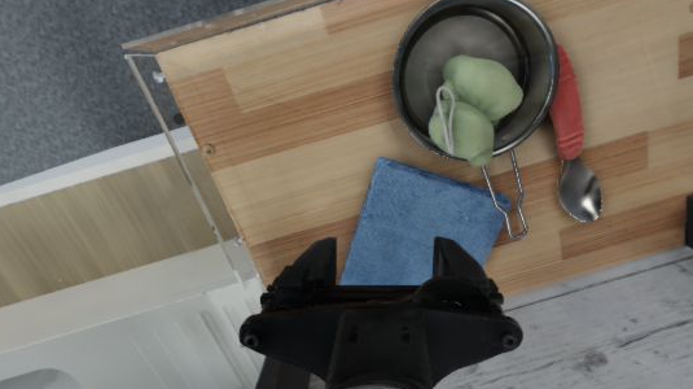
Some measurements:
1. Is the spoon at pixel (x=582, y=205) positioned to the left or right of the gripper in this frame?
right
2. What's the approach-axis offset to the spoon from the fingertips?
~8 centimetres
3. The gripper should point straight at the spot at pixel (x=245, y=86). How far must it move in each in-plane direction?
9 centimetres to the left; 9 centimetres up
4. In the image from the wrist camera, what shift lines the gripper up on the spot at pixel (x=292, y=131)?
6 centimetres to the left; 6 centimetres up
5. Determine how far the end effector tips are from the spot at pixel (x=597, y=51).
~20 centimetres
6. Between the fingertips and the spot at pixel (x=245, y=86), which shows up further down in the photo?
the fingertips
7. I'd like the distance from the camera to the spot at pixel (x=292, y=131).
~23 centimetres
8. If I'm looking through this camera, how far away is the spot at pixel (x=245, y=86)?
~22 centimetres
